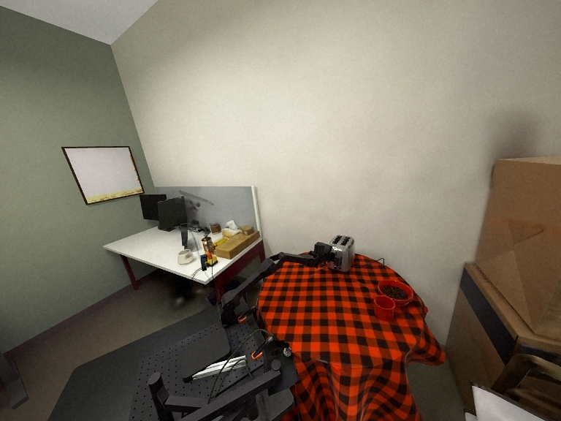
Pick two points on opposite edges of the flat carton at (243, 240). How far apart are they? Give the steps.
Physical size ≈ 46.5 cm
Edges: (218, 256), (258, 232)
Size in the image = √((258 − 218)² + (256 − 232)²) = 47 px
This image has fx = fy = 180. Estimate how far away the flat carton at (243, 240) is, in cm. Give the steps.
Depth = focal length × physical size / size in the image = 180 × 46.5 / 47 = 178.1 cm
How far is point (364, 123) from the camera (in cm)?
124.8
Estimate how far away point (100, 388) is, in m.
0.71
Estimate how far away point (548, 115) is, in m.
0.88
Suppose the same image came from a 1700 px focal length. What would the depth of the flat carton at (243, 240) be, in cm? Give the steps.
Depth = focal length × physical size / size in the image = 1700 × 46.5 / 47 = 1681.9 cm
